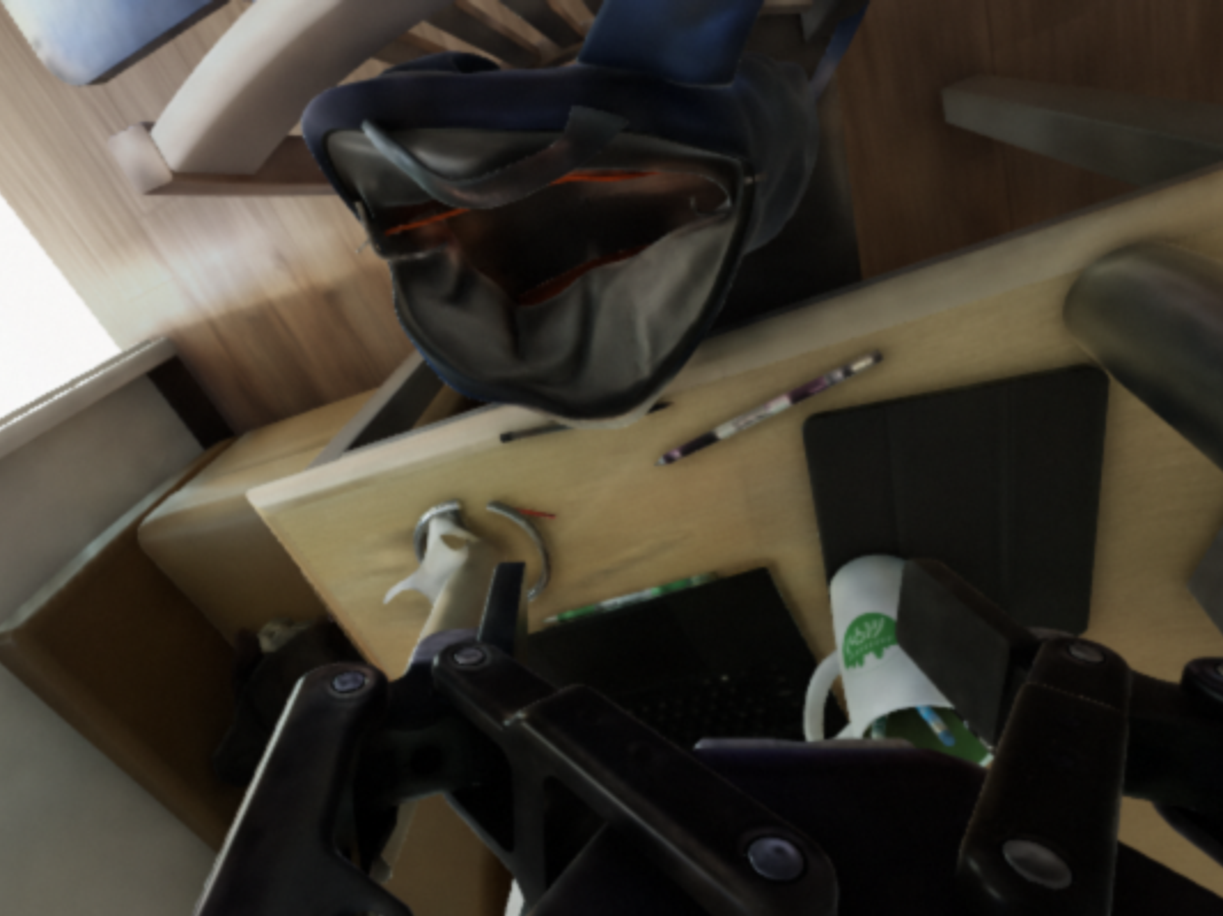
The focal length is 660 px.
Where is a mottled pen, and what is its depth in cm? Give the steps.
Position in the image: (866, 359)
Edges: (656, 466), (881, 353)
Span in pixels = √((881 - 656)² + (466 - 353)²) = 252 px
Real span ≈ 18.2 cm
Depth = focal length × real span / span in pixels = 660 × 18.2 / 252 = 47.7 cm
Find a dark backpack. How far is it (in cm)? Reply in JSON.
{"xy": [581, 260], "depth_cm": 57.1}
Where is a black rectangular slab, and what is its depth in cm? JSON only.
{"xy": [1015, 510], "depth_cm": 49.8}
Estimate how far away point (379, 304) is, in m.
1.365
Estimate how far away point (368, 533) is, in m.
0.655
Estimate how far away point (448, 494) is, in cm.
61.0
